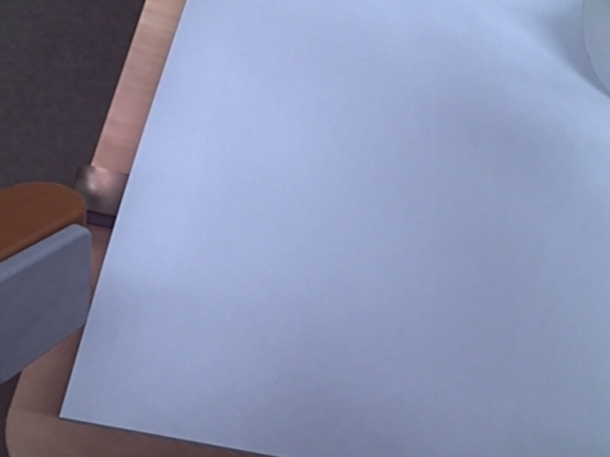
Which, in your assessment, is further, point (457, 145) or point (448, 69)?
point (448, 69)

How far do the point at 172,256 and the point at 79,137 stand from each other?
0.828 metres

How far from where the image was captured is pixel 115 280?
215 mm

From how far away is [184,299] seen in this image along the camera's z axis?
0.219 metres

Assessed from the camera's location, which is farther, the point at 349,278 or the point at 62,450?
the point at 349,278

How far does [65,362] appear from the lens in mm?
219

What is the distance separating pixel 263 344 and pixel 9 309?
12.0 cm

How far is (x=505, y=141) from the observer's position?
303 mm

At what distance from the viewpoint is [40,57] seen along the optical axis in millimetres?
1035

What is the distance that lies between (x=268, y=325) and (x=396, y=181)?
85 millimetres

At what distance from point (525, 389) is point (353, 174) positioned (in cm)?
10.2

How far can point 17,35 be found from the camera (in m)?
1.042

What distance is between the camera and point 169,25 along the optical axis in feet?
0.995

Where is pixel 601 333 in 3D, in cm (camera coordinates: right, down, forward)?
(11.6, 4.1, 26.6)

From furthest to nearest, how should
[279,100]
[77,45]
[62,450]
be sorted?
[77,45] > [279,100] > [62,450]

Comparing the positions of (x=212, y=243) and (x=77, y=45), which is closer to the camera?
(x=212, y=243)

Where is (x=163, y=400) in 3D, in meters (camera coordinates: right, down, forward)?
(-0.043, 0.052, 0.202)

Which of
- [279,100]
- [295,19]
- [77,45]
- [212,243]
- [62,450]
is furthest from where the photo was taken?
[77,45]

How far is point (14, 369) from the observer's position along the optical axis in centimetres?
11.5

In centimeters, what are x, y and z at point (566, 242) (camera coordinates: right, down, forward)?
(11.0, 0.6, 28.4)

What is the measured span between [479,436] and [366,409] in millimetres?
41

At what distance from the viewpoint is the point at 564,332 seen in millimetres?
261

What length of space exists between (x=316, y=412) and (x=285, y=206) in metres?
0.076
